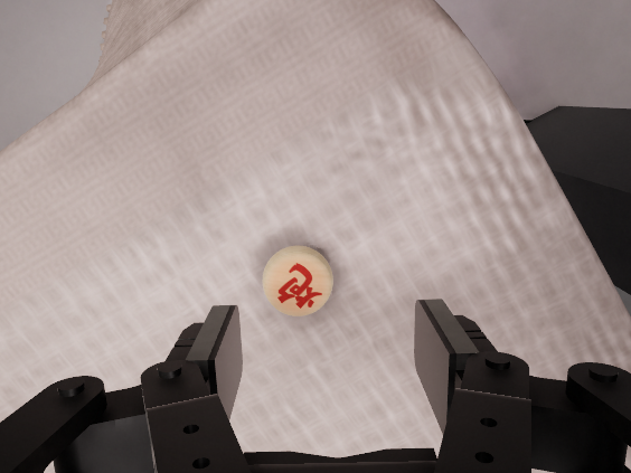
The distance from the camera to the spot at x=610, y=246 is 589 millimetres.
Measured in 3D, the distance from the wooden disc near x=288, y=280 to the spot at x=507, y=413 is 109 millimetres.
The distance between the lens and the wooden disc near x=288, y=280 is 186 millimetres.
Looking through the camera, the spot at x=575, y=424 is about 104 millimetres away.
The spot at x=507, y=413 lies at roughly 86 millimetres from the camera.
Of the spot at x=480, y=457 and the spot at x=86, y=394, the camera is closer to the spot at x=480, y=457.
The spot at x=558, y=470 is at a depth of 107 millimetres.
